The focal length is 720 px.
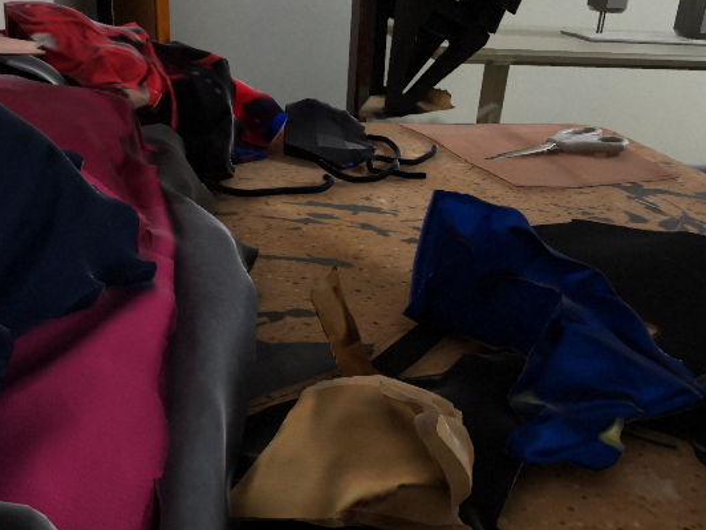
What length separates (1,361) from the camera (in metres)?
0.182

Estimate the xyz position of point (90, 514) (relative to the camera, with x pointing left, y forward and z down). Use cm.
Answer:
(7.1, 19.7, 6.7)

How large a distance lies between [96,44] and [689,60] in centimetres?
168.9

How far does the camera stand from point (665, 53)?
73.88 inches

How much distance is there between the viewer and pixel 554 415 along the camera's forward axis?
0.319 m

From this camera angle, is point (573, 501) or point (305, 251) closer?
point (573, 501)

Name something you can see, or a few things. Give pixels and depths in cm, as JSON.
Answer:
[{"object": "royal blue scrap", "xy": [527, 282], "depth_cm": 38.5}, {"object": "beige fabric scrap", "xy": [410, 476], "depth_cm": 24.3}, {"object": "folded grey fabric", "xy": [182, 226], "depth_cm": 37.4}]

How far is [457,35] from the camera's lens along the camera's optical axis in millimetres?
467

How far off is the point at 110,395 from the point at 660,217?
0.549m

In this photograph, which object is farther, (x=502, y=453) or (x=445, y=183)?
(x=445, y=183)

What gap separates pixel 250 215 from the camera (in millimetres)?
589

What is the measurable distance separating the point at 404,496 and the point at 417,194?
450 millimetres

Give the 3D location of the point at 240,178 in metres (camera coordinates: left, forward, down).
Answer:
(0.105, 0.675, -0.081)

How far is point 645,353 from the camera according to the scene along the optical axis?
37.7 centimetres

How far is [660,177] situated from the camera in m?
0.754

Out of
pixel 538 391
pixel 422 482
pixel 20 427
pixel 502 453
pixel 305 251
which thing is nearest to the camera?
pixel 20 427

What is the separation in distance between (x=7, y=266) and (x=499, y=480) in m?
0.206

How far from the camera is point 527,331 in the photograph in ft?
1.253
